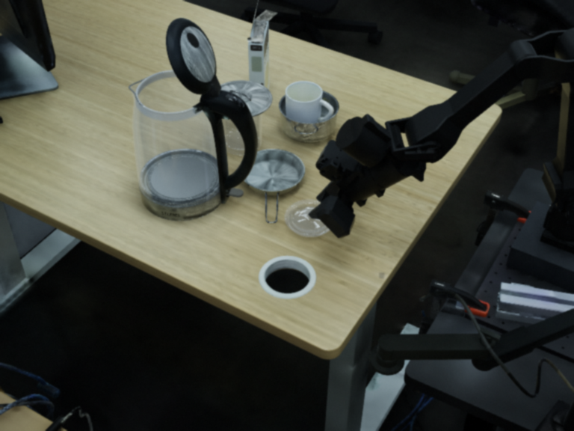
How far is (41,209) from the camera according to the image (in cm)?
144.9

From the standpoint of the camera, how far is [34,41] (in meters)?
1.532

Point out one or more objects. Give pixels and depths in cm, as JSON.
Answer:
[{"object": "clear glass kettle", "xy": [189, 177], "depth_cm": 136.5}, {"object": "silver pan", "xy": [272, 170], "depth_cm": 153.0}, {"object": "silver pot", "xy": [312, 132], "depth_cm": 154.4}]

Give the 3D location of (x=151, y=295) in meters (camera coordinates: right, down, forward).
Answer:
(-0.397, 0.235, 2.352)

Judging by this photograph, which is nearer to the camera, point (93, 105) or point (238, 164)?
point (238, 164)

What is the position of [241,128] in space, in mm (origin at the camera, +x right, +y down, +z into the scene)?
(-76, -144, 1326)

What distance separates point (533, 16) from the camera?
266.7cm

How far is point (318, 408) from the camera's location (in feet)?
6.817

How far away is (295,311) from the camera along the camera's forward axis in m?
1.280

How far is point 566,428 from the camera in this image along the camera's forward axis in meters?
1.195

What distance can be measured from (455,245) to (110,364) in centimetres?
110.5

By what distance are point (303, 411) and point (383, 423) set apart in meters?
0.206

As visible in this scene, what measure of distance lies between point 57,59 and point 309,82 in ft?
1.982

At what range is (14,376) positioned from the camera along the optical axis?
2.145 m

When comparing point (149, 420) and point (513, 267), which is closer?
point (513, 267)

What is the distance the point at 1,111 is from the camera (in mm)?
1663

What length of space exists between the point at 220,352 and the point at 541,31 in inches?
57.07

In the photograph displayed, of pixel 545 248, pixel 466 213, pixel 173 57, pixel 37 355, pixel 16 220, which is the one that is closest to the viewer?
pixel 173 57
